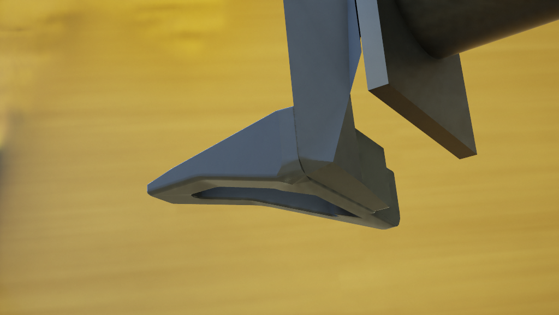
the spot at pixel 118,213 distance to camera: 118.5 cm
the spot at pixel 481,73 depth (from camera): 138.9 cm
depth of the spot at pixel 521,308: 117.5 cm
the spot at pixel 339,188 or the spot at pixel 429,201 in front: the spot at pixel 339,188
